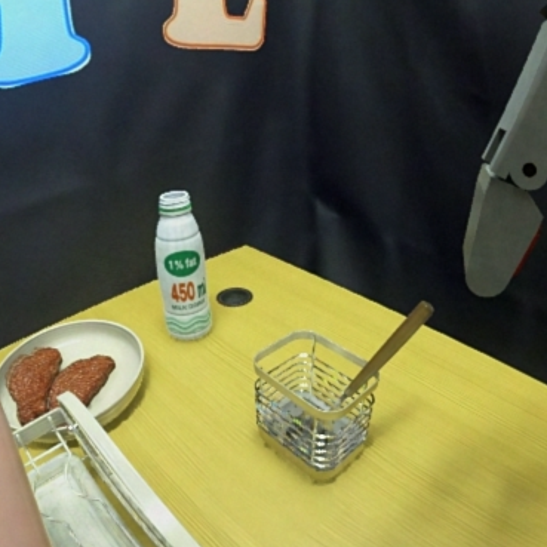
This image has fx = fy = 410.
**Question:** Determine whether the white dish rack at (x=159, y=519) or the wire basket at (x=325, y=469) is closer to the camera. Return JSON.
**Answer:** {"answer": "white dish rack"}

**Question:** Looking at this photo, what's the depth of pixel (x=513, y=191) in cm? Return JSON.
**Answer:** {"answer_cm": 14}

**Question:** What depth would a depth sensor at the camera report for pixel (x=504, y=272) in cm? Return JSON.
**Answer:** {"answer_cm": 15}

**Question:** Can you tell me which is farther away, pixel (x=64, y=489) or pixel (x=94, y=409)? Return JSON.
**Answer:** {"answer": "pixel (x=94, y=409)"}

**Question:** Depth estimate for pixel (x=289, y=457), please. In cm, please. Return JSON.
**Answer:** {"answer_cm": 36}

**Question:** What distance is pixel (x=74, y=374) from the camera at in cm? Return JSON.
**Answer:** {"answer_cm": 46}

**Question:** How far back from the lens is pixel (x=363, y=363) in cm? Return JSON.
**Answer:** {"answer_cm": 35}

